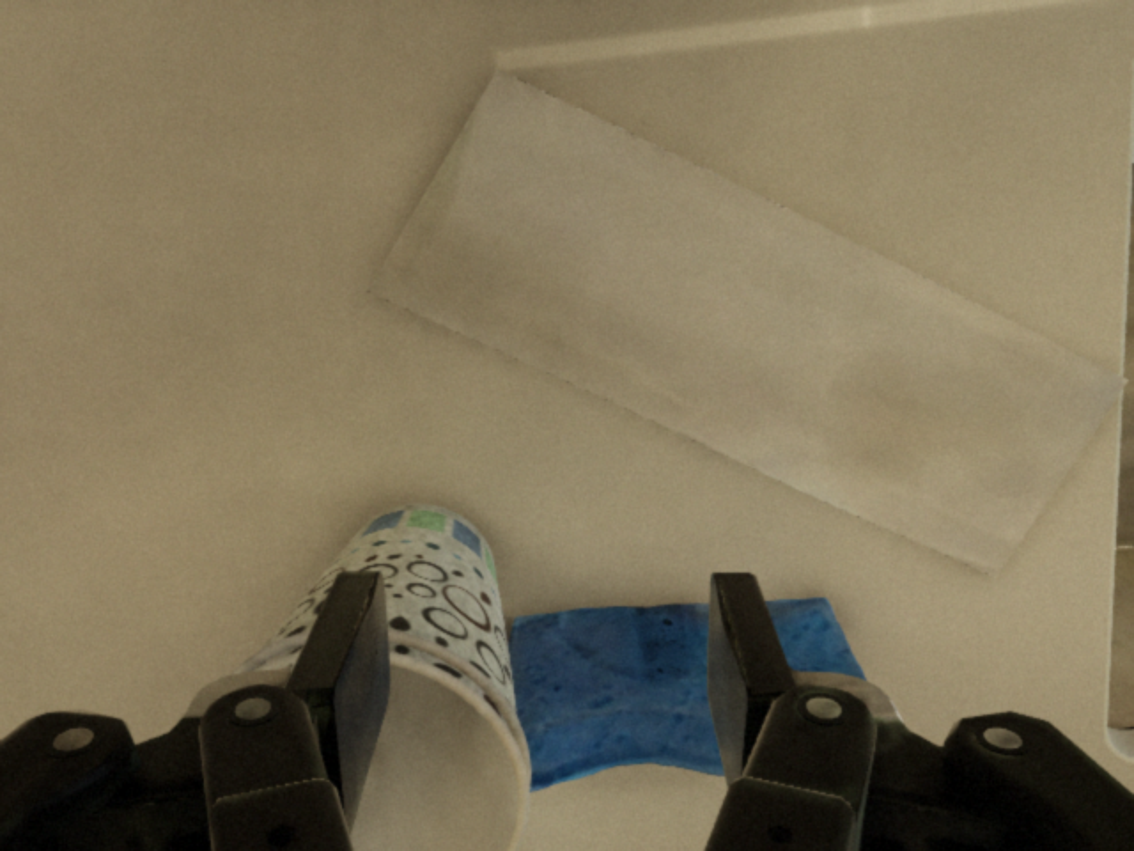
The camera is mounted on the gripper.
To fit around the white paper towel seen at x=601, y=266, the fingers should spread 0.082m.
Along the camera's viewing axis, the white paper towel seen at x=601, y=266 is 0.360m out.
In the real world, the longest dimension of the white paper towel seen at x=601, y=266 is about 0.235m.
